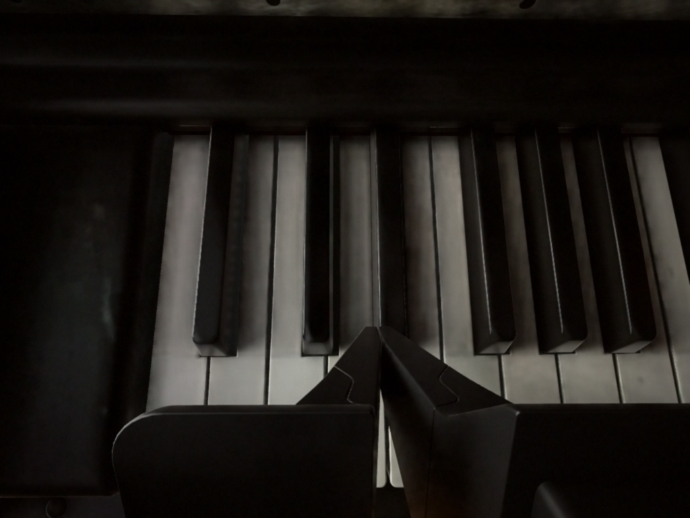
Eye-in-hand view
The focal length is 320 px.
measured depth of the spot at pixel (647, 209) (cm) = 15
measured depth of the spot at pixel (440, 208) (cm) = 14
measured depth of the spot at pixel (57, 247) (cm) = 13
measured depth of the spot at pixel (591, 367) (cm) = 13
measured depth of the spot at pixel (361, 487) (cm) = 4
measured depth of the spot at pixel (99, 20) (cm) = 11
